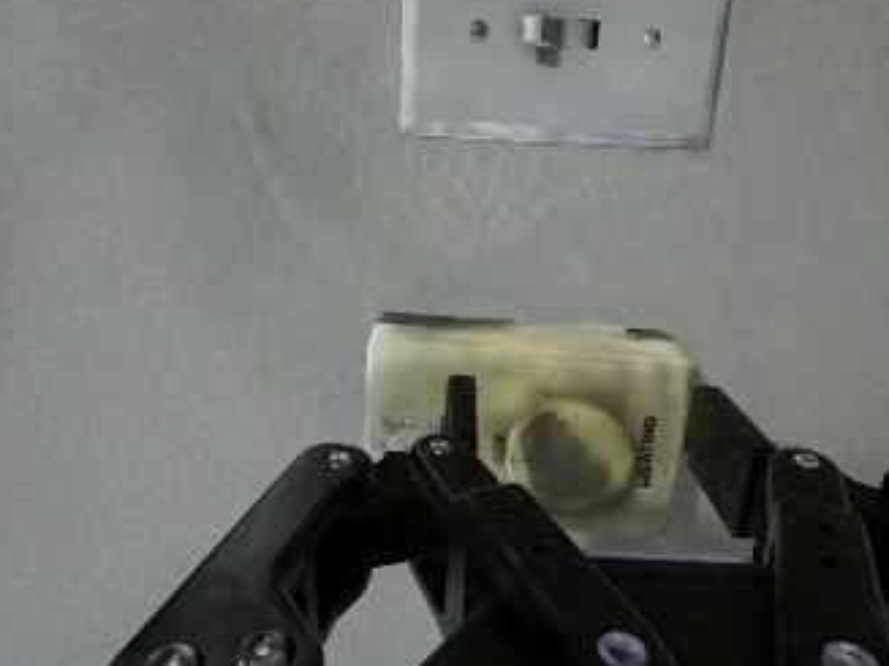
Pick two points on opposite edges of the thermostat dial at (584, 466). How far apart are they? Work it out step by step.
Physical size ≈ 4.4 cm
Endpoints: (529, 410), (615, 497)
Size in the image = sqrt((615 - 529)^2 + (497 - 410)^2) = 122 px
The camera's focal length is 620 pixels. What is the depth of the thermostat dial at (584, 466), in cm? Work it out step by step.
Depth = focal length * physical size / size in the image = 620 * 4.4 / 122 = 22.4 cm
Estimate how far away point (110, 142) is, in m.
0.23
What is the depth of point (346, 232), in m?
0.24
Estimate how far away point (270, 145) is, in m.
0.23
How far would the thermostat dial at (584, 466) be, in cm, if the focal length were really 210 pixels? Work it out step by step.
Depth = focal length * physical size / size in the image = 210 * 4.4 / 122 = 7.6 cm
